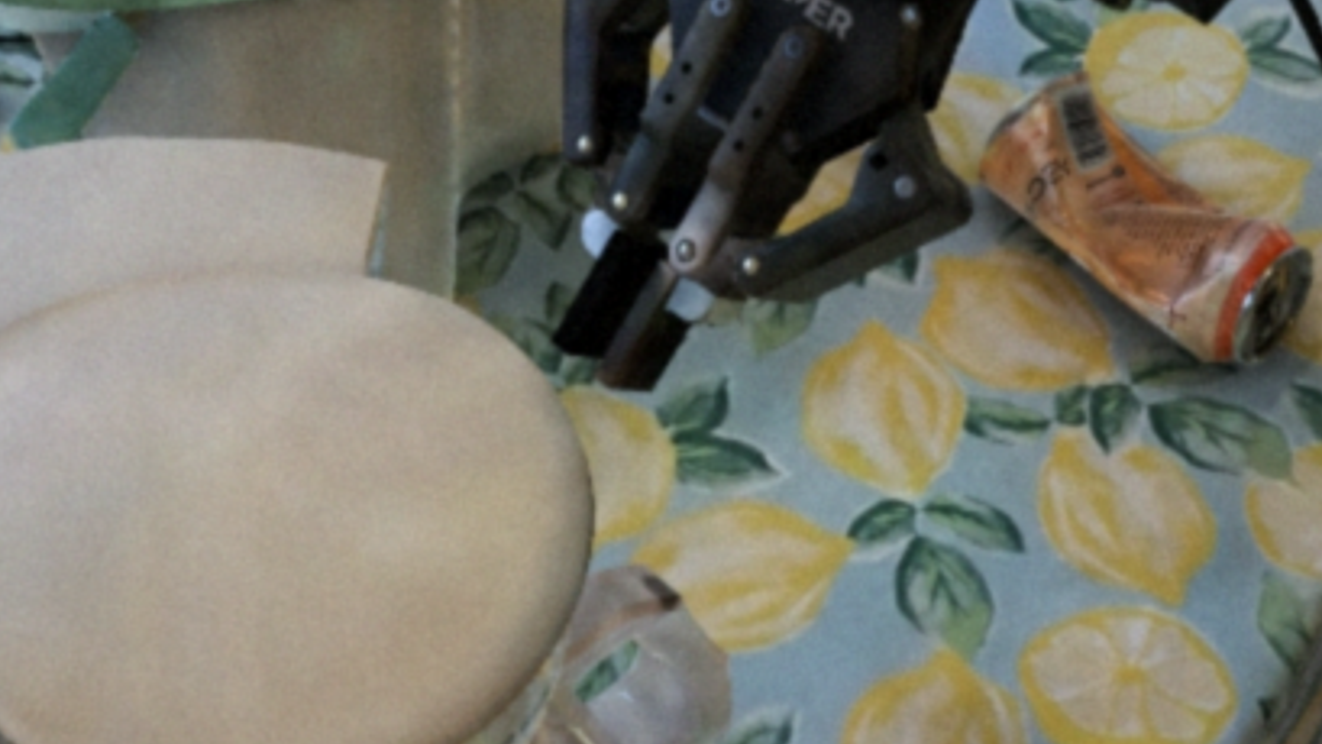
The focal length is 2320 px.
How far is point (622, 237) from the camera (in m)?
0.614
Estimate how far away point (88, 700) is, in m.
0.511
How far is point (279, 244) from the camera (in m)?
0.600
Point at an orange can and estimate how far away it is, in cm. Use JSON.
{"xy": [1184, 250], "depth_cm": 94.5}
